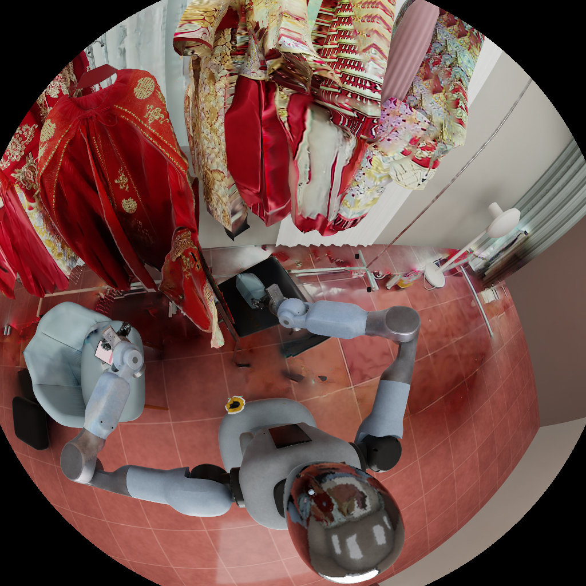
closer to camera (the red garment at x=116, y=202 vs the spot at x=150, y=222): The red garment at x=116, y=202
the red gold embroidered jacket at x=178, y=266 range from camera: 64.0 cm
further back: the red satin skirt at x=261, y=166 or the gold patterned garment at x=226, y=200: The gold patterned garment
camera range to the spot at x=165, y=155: 43.0 cm
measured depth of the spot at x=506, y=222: 111.6 cm
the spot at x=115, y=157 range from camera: 41.0 cm
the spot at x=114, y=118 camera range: 30.8 cm
